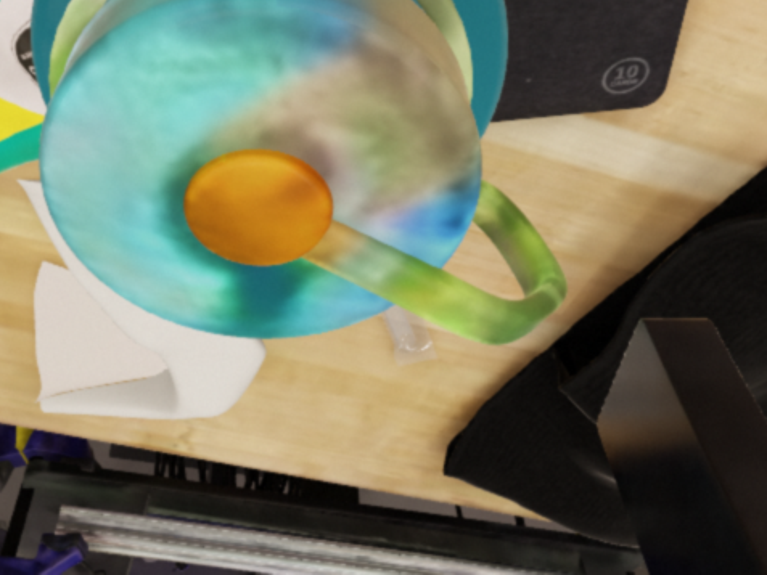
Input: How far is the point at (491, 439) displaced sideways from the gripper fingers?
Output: 13.1 centimeters right.
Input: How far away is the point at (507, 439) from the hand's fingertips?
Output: 44.5 centimeters.
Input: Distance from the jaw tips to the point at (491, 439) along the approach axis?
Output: 22.3 centimeters.
